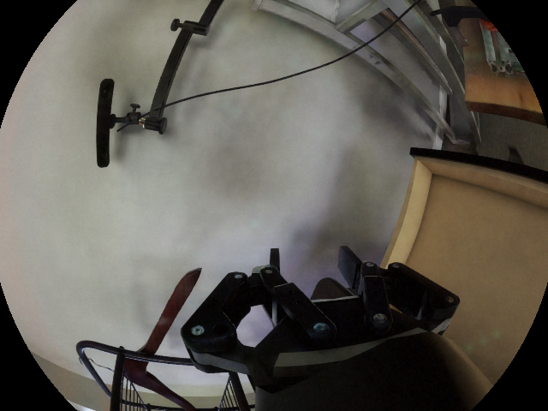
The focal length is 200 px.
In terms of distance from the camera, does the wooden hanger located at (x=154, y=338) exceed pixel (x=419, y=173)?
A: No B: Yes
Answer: A
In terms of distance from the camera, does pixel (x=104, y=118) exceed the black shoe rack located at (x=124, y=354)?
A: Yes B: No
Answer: A
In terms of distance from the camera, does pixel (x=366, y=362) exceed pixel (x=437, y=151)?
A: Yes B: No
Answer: B
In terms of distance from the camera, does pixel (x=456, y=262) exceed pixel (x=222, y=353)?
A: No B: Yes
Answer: B
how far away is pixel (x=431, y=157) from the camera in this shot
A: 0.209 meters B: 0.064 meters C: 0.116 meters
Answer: A
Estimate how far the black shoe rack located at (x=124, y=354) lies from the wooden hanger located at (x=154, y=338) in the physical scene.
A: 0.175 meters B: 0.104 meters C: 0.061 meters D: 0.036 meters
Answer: C
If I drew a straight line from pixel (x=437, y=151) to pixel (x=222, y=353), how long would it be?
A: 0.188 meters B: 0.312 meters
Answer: B
